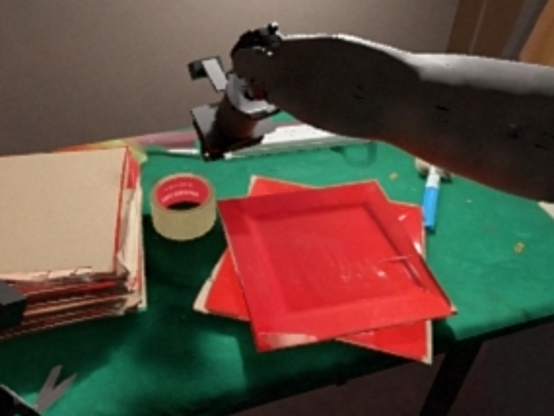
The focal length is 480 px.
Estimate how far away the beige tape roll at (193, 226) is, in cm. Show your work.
Real size ≈ 8.5 cm
Edge pixels: (151, 209), (213, 202)
Size in the image = √((213 − 151)² + (209 − 202)²) = 62 px
Distance from the camera = focal length × real size ÷ size in the image = 480 × 8.5 ÷ 62 = 65.8 cm
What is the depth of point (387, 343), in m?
0.534
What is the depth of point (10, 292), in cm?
38.2
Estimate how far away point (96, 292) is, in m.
0.537
